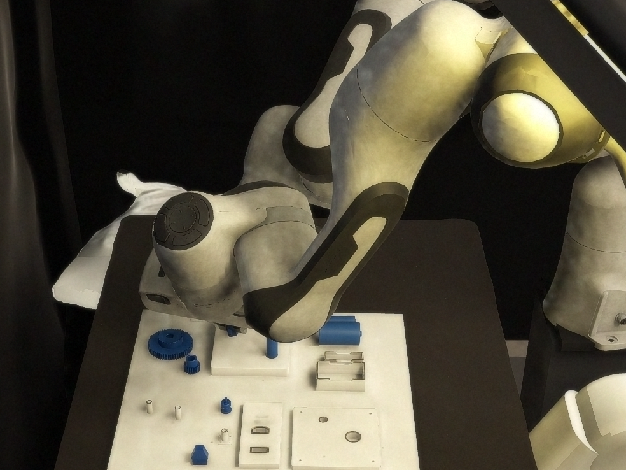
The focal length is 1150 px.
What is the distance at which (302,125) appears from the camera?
1451 mm

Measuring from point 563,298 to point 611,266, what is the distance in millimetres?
92

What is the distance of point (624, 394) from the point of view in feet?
5.032

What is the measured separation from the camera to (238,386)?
154.9 cm

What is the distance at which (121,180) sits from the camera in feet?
8.285

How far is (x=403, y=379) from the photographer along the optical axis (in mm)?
1570

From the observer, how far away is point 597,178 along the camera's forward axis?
5.182ft

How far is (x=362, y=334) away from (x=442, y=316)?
5.25 inches

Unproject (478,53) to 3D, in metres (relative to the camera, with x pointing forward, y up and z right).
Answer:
(1.041, 0.165, 0.150)

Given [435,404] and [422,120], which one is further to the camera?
[435,404]

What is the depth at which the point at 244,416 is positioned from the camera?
1.486 meters

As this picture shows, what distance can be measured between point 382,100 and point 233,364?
603 millimetres

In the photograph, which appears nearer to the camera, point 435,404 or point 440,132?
point 440,132

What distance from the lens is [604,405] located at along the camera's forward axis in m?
1.532

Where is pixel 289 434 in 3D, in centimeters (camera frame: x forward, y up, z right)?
(147.0, -25.5, -3.0)

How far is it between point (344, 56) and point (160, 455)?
0.562 metres

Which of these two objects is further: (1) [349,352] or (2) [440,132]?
(1) [349,352]
